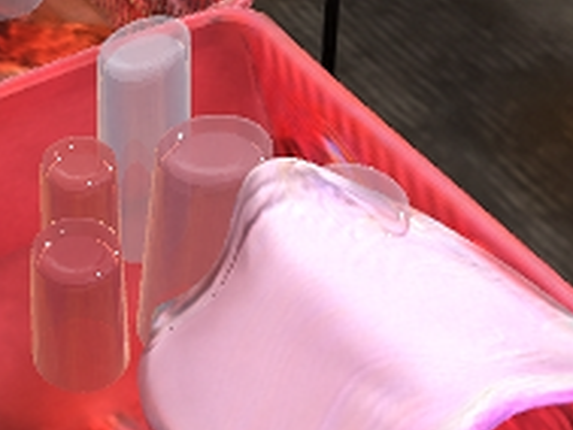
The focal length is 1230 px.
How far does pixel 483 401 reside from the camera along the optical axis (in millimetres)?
467

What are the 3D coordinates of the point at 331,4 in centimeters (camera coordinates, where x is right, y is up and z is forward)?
(5.6, 26.2, 153.1)

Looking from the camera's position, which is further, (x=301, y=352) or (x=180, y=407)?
(x=180, y=407)

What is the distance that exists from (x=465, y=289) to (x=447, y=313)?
0.025 meters

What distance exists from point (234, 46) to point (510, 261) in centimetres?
21.8

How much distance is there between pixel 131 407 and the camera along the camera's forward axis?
0.630 m

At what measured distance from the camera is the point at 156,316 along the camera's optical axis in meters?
0.585

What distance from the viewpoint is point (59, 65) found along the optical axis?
0.648 metres

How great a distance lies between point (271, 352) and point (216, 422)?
4.0 cm

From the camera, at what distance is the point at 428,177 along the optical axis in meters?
0.607

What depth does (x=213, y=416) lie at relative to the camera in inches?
20.45

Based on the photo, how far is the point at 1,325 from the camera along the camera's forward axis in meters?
0.660

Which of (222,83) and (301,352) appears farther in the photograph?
(222,83)

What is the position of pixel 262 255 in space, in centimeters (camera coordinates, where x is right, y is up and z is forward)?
(-1.0, -1.7, 52.1)

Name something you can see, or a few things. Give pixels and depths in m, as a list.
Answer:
- cloth (401,377): 0.479 m

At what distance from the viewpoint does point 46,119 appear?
0.659 metres

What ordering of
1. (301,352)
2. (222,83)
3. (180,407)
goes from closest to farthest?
(301,352), (180,407), (222,83)

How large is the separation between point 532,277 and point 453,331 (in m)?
0.085
